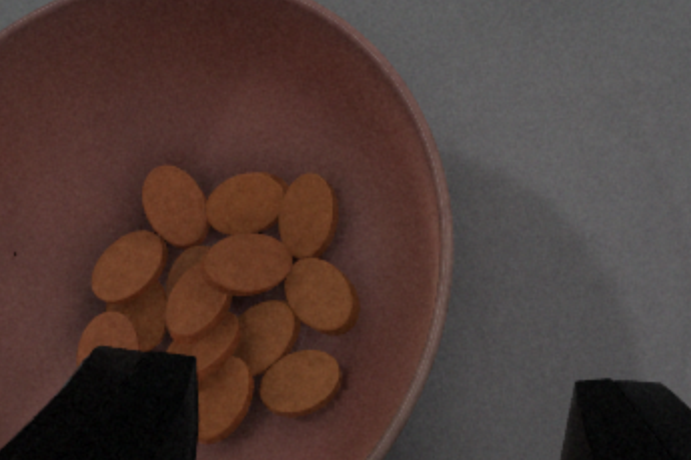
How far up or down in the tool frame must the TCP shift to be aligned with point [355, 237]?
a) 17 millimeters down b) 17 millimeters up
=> a
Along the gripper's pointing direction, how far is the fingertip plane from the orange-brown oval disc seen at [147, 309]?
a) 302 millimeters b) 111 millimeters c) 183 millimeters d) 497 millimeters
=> b
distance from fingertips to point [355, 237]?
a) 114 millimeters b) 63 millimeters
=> a
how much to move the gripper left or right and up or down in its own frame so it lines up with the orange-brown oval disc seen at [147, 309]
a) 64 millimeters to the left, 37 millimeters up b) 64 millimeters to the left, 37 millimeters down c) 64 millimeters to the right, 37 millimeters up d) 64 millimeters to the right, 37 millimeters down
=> b
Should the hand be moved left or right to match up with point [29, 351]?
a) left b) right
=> a
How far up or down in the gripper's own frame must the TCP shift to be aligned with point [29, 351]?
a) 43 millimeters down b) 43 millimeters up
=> a
